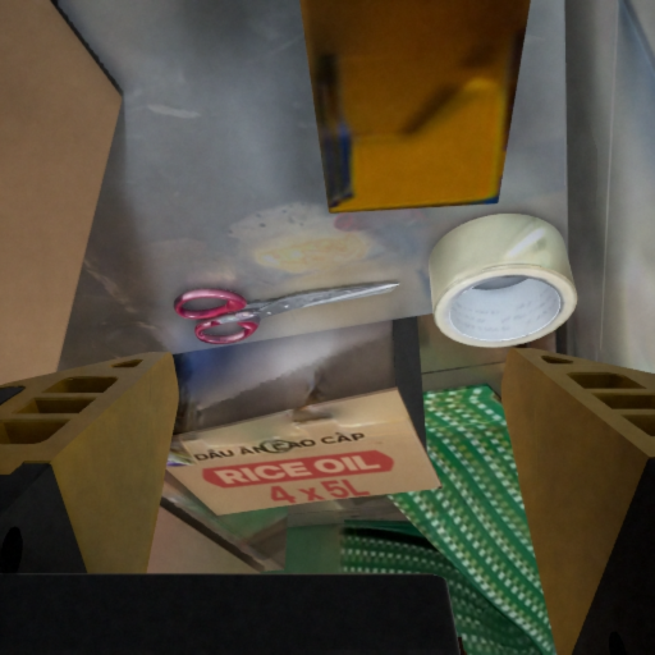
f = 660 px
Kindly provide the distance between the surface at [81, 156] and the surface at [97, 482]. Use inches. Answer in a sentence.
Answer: The surface at [81, 156] and the surface at [97, 482] are 10.0 inches apart.
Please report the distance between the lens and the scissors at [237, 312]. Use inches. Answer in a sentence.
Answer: The estimated depth of the scissors at [237, 312] from the camera is 21.5 inches.
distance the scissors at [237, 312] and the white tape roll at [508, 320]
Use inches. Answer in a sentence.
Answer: The scissors at [237, 312] and the white tape roll at [508, 320] are 8.5 inches apart.
